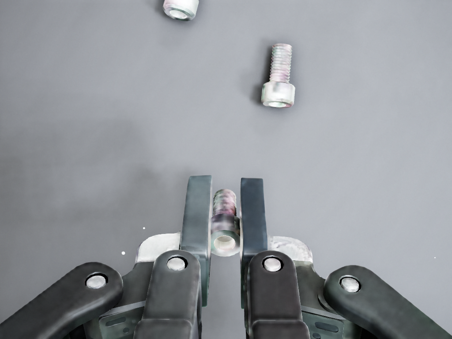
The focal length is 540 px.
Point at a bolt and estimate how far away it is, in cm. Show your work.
Pixel: (280, 68)
Edges: (276, 108), (282, 43)
Size in pixels = √((282 - 276)² + (108 - 43)²) = 65 px
Physical size ≈ 2.5 cm
Distance = focal length · physical size / size in pixels = 540 · 2.5 / 65 = 20.8 cm
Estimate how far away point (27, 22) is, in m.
0.217
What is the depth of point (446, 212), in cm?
22.4
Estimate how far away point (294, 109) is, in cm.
22.1
